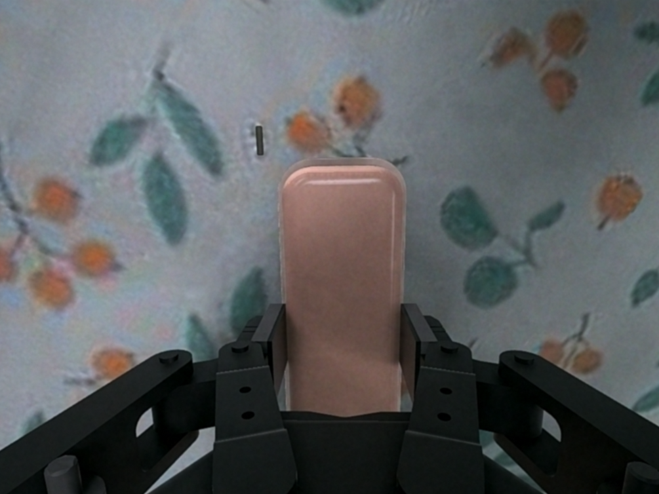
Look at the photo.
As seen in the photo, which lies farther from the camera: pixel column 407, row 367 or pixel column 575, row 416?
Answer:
From the camera's viewpoint, the farther of pixel column 407, row 367 and pixel column 575, row 416 is pixel column 407, row 367.
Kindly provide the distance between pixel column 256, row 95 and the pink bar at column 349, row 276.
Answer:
A straight line from pixel column 256, row 95 to the pink bar at column 349, row 276 would be 0.097 m long.
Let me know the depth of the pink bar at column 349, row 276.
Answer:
The distance from the camera to the pink bar at column 349, row 276 comes out to 0.140 m.
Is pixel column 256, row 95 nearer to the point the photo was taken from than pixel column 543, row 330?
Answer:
Yes
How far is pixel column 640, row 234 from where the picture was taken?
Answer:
The distance from the camera to pixel column 640, row 234 comes out to 0.219 m.
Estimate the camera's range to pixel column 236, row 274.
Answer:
In camera coordinates, pixel column 236, row 274 has a depth of 0.202 m.
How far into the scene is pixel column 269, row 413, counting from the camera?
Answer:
The estimated depth of pixel column 269, row 413 from the camera is 0.075 m.
